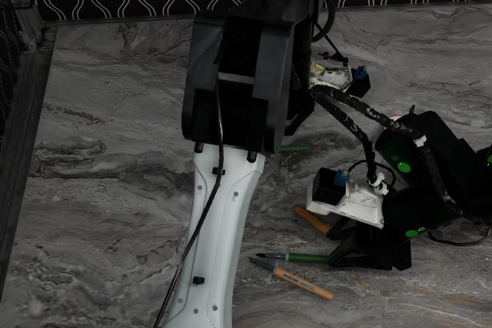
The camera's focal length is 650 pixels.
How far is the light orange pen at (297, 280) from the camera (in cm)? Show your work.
Physical span ≈ 12.1 cm
Edges: (249, 258), (333, 297)
Apparent span = √((333 - 249)² + (297 - 258)²) = 93 px
Depth = focal length × physical span / apparent span = 650 × 12.1 / 93 = 84.6 cm
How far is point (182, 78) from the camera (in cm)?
106.6
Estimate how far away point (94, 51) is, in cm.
110.7
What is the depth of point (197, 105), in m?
0.619
